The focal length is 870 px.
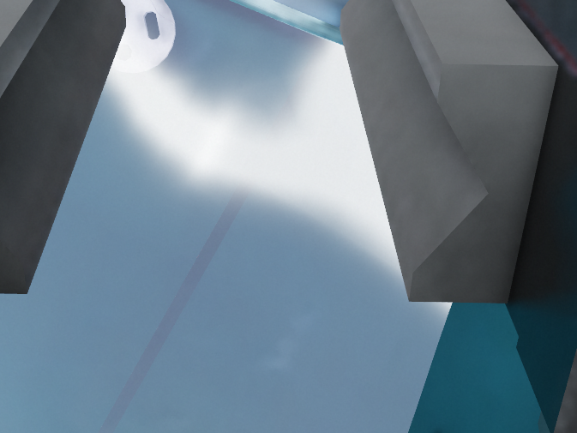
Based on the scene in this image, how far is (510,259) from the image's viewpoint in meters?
0.07

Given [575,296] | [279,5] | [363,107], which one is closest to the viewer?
[575,296]

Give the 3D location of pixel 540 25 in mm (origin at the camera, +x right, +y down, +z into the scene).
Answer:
(18, -13, 61)

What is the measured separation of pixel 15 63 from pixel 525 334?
0.134 feet

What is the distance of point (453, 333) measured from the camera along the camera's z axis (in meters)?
0.20

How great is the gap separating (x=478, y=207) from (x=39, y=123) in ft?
0.13

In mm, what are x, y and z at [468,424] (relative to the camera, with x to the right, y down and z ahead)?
(41, 48, 201)

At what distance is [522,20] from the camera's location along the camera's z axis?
0.06 meters

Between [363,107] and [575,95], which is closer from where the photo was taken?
[575,95]

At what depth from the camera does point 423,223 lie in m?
0.07

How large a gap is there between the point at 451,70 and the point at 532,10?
0.01 meters

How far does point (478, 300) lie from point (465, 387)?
0.14 meters

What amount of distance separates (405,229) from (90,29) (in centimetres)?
5.0

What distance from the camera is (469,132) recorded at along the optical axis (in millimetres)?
59

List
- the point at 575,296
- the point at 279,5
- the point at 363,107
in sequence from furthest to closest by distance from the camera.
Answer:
1. the point at 279,5
2. the point at 363,107
3. the point at 575,296

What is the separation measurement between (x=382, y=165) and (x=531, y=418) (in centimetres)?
14.0

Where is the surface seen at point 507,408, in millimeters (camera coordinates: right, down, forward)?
(50, 44, 201)

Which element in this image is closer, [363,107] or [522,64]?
[522,64]

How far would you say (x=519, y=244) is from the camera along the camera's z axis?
0.06m

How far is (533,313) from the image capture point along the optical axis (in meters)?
0.06

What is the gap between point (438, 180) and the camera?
69 millimetres

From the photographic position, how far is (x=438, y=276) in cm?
6.5
